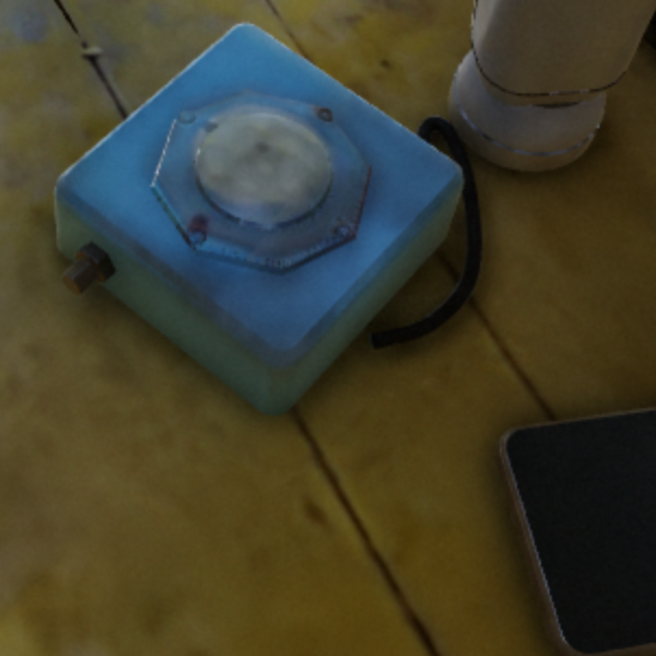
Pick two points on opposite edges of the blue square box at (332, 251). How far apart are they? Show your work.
Real span ≈ 12.7 cm
Endpoints: (124, 120), (445, 323)
Span in the image = sqrt((445 - 124)^2 + (323 - 120)^2) = 380 px
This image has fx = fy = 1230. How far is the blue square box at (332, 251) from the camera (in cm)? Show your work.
Distance = focal length * real span / span in the image = 1230 * 12.7 / 380 = 41.1 cm
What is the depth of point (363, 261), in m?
0.391
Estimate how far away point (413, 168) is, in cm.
41.1
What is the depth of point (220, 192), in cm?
39.0
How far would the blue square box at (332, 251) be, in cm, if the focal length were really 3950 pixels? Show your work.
Distance = focal length * real span / span in the image = 3950 * 12.7 / 380 = 132.0 cm
